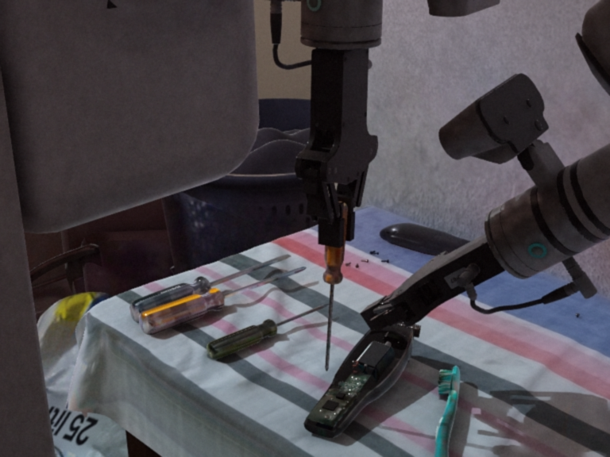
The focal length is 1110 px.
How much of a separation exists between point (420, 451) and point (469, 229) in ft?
1.256

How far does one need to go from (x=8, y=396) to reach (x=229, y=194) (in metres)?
1.195

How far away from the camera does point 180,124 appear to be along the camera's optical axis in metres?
0.623

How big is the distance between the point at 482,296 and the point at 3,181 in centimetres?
59.7

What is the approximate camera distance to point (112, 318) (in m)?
1.021

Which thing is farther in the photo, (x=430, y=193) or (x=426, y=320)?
(x=430, y=193)

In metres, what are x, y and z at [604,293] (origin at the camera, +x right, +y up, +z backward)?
(0.282, -0.062, -1.043)

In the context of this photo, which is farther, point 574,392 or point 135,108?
point 574,392

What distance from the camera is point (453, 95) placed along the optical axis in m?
1.118

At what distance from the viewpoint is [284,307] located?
1034 millimetres

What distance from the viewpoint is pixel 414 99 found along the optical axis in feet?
3.812

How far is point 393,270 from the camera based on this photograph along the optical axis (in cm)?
110.5

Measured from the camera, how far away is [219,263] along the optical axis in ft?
3.697

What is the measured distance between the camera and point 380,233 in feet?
3.870

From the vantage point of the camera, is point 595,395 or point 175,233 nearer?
point 595,395

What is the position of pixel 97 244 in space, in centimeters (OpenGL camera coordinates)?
(-43.7, -3.4, -232.4)

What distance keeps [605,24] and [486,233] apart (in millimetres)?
307
